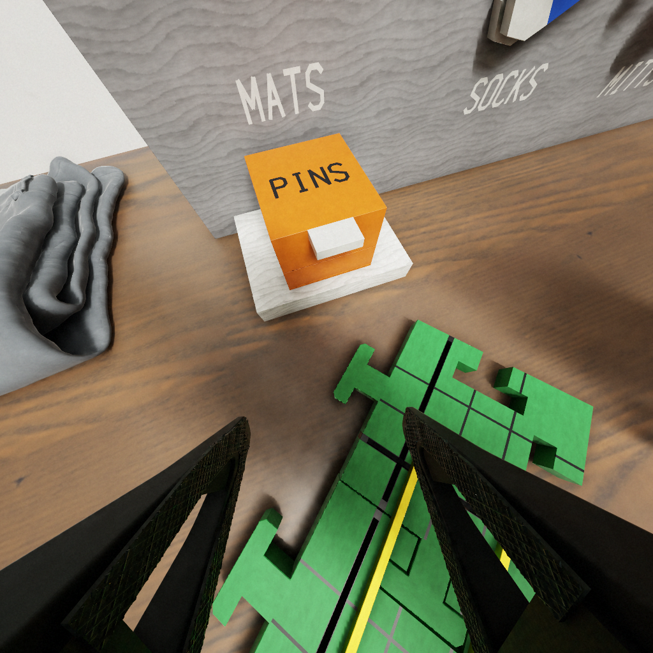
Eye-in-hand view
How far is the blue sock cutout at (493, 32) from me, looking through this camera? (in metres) 0.141 m
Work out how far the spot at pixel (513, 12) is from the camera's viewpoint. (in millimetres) 128 mm
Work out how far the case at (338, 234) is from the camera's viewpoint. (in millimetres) 118 mm
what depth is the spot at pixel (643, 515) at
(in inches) 5.1 in
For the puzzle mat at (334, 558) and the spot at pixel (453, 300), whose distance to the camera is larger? the spot at pixel (453, 300)
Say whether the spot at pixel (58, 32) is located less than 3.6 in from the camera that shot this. no
